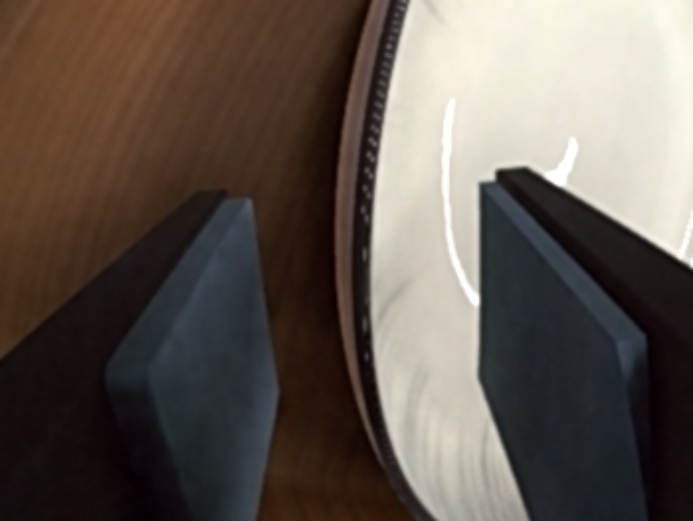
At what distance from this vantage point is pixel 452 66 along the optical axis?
3.71 inches

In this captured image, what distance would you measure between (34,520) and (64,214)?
0.203 feet

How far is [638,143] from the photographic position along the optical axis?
0.432 ft

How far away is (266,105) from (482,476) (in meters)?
0.090

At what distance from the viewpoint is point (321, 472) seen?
115mm

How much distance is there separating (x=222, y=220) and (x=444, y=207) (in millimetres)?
54

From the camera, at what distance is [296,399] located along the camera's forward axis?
0.106 m

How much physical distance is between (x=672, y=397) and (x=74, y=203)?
0.076 m

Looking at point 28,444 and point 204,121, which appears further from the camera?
point 204,121

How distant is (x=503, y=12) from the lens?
98mm

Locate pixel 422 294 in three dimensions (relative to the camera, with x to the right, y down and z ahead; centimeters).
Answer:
(1.4, 0.6, 10.4)

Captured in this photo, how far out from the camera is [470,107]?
99 millimetres

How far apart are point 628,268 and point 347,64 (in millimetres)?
68

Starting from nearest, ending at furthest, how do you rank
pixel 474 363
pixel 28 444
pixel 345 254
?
pixel 28 444
pixel 345 254
pixel 474 363

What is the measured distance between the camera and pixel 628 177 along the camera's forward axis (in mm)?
132

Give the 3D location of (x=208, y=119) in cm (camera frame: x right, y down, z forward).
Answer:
(-2.1, -2.1, 8.2)

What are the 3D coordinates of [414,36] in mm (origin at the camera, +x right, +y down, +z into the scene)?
(11, -35, 85)

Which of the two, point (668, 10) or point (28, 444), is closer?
point (28, 444)

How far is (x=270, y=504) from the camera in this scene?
0.332 feet

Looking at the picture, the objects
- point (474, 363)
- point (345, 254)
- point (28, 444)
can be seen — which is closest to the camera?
point (28, 444)

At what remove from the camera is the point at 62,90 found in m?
0.070

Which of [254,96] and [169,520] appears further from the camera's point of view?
[254,96]

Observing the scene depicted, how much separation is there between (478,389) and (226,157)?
0.244ft
